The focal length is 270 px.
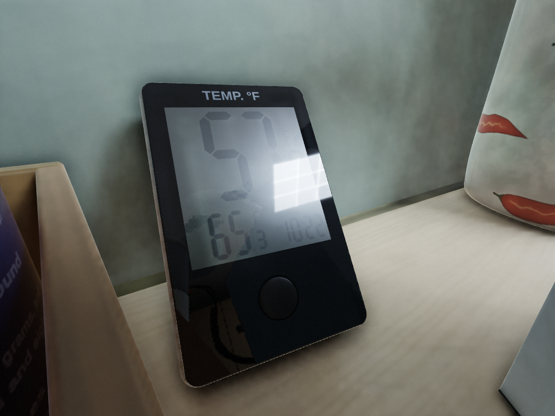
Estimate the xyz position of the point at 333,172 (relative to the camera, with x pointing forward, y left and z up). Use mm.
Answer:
(166, -34, 22)

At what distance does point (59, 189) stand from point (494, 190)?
0.782 feet

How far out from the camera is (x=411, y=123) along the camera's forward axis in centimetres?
19.1

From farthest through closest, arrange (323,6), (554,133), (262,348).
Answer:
1. (554,133)
2. (323,6)
3. (262,348)

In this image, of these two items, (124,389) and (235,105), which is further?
(235,105)

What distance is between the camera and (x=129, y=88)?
95 mm

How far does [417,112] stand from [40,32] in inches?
7.93

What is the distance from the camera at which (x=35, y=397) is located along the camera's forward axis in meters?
0.044

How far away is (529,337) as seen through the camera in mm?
67

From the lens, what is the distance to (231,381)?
3.05 inches

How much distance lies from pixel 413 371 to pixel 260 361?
4.7 centimetres

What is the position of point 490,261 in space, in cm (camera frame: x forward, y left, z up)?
(13.5, -10.7, -2.7)

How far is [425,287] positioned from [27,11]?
0.547ft

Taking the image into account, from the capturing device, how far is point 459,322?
0.326 ft

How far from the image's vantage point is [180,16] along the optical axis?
96mm

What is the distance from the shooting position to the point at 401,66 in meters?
0.165

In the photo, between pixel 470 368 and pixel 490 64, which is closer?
pixel 470 368
